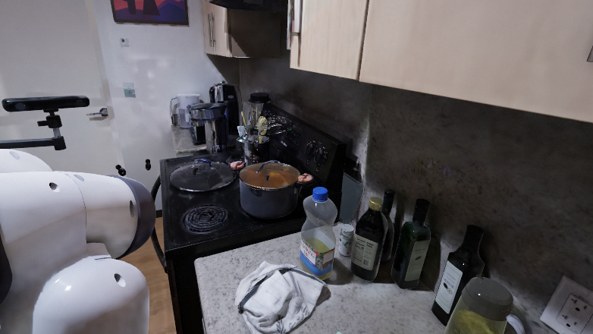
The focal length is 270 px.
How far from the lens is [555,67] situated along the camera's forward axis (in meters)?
0.268

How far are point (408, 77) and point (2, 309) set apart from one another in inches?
20.16

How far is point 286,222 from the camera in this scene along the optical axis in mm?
984

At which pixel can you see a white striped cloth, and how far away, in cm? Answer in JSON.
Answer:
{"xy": [287, 300], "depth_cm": 71.6}

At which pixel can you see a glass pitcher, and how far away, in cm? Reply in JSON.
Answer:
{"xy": [489, 304], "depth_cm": 58.5}

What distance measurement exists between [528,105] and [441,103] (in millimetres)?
438

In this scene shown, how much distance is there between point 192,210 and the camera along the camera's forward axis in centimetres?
102.9

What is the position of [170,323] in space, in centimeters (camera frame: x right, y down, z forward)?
(-73.3, 89.8, 157.8)

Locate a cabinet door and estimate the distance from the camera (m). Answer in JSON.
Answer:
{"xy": [324, 34], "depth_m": 0.581}

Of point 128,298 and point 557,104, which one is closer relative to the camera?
point 128,298

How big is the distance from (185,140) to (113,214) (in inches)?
67.96

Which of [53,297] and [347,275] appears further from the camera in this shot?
[347,275]

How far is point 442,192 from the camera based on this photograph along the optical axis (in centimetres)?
74.2

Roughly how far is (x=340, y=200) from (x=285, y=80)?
77.6 cm

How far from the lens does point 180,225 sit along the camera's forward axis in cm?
94.3

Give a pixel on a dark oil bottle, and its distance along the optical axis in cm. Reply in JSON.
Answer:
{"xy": [410, 264], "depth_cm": 78.2}

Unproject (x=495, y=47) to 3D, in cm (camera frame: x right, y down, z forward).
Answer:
(21.9, -13.4, 30.7)

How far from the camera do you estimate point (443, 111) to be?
700mm

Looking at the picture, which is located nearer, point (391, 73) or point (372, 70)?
point (391, 73)

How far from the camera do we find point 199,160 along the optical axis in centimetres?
124.2

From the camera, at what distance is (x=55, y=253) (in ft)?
0.733
